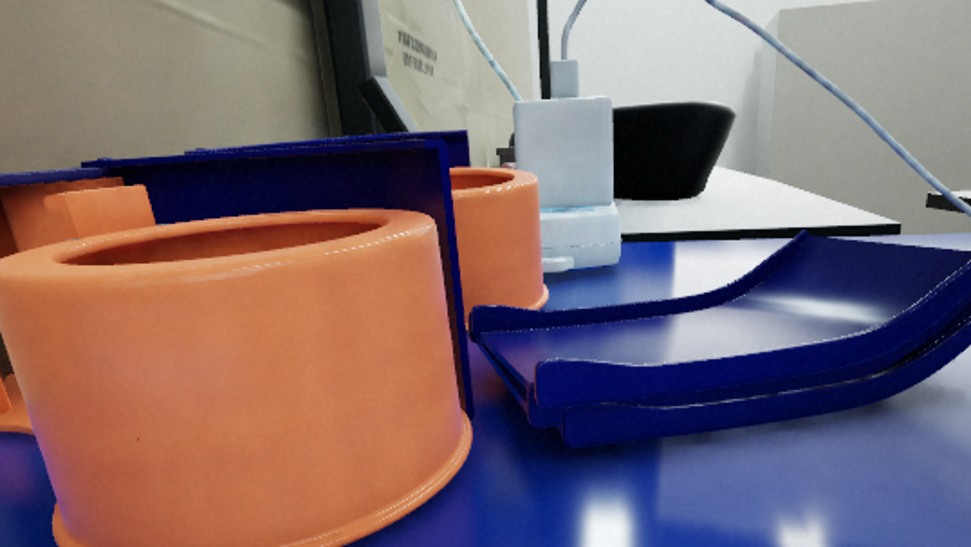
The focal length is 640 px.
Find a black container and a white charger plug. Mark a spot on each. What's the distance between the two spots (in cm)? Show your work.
Black container: pixel (672, 139), depth: about 66.5 cm
White charger plug: pixel (551, 139), depth: about 31.3 cm
Offset across the image: about 18.2 cm
Depth offset = 66.5 - 31.3 = 35.2 cm
Distance = sqrt(offset across the image^2 + depth offset^2) = sqrt(18.2^2 + 35.2^2) = 39.6 cm
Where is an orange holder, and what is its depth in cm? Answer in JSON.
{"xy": [329, 408], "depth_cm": 9.9}
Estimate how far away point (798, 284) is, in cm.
18.5
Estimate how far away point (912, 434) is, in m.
0.13
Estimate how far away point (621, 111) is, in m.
0.70
